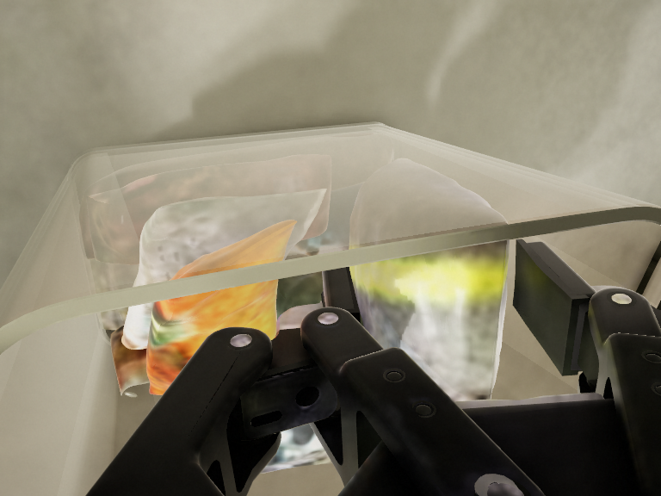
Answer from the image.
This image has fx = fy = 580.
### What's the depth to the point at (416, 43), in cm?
That's 25.2 cm.

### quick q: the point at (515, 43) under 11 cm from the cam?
nope

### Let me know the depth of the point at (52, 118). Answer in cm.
21.6 cm, roughly.

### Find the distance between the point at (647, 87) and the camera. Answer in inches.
11.9 in.

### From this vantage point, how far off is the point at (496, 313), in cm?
It's 16.4 cm away.

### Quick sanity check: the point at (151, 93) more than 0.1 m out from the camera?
yep

